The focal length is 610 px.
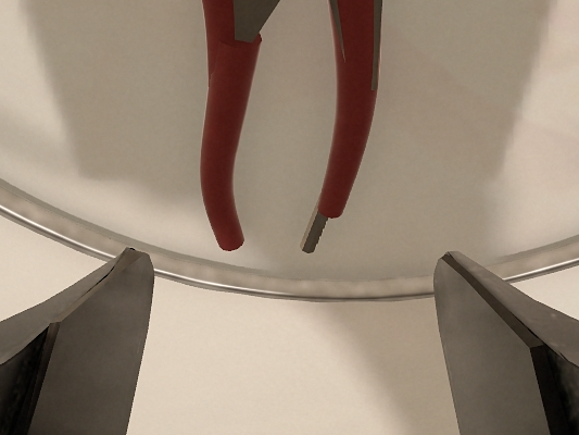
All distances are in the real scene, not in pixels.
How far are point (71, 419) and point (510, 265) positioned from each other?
17.7 centimetres

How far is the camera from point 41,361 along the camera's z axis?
9.3 centimetres

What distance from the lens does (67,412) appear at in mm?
100

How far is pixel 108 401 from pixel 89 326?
2.1 cm

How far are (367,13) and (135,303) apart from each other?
8.8cm

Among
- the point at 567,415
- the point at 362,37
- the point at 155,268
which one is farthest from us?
the point at 155,268

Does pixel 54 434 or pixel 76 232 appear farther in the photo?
pixel 76 232

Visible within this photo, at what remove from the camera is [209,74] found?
0.164 m

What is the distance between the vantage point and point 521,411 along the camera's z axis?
94 mm

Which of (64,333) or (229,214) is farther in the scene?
(229,214)

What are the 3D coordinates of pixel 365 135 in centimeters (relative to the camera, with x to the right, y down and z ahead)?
(2.2, -2.4, 17.6)

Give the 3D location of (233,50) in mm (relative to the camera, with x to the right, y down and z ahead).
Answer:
(-14, -42, 154)

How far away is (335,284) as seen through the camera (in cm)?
23.7

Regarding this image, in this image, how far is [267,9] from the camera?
0.492 feet

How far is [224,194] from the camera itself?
0.193 m

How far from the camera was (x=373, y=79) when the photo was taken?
16.1cm

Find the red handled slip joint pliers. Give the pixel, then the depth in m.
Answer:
(224,59), 0.157 m
